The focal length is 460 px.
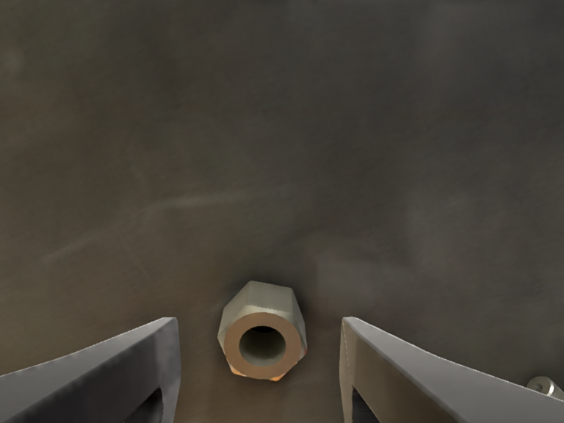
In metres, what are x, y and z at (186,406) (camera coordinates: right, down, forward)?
(-0.025, 0.051, 0.119)

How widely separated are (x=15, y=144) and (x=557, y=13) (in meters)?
0.115

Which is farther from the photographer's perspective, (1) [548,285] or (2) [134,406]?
(1) [548,285]

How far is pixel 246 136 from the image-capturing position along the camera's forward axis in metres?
0.098

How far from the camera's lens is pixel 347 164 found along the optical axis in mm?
100

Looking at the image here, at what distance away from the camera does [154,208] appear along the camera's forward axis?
102 millimetres

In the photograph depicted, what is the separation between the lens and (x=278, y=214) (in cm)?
10.3

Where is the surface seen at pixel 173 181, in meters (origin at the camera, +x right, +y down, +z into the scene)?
(-0.024, -0.007, 0.101)

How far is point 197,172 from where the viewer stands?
0.100 m

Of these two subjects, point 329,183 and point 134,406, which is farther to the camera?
point 329,183

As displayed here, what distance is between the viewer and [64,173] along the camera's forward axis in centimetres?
10.0

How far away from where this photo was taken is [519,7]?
0.091 metres

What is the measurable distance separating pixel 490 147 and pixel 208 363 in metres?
0.084

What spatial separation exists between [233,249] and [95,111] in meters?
0.042

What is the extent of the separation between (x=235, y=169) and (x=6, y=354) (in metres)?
0.076

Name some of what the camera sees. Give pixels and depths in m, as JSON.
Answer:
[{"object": "large nut", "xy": [253, 355], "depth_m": 0.102}]

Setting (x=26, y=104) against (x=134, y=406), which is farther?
(x=26, y=104)

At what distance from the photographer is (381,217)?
0.339ft
